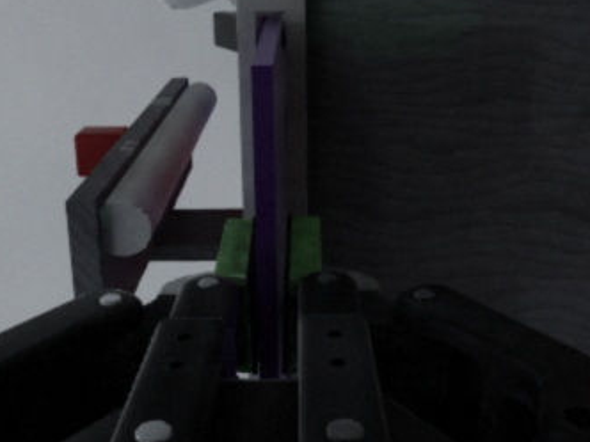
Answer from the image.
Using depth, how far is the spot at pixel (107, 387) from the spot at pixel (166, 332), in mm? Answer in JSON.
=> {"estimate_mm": 29}
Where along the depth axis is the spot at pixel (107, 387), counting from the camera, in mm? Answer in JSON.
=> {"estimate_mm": 160}
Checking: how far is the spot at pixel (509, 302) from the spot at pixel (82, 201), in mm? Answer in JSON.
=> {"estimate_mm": 142}
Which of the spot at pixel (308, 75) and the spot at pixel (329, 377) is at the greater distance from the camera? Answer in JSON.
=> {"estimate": "spot at pixel (308, 75)"}
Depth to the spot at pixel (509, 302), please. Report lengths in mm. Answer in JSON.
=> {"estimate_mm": 258}
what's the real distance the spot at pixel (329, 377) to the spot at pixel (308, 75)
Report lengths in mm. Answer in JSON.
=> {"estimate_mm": 128}
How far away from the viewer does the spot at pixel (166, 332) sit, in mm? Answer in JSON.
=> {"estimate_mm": 138}
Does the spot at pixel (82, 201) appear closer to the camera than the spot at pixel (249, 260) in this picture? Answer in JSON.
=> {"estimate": false}
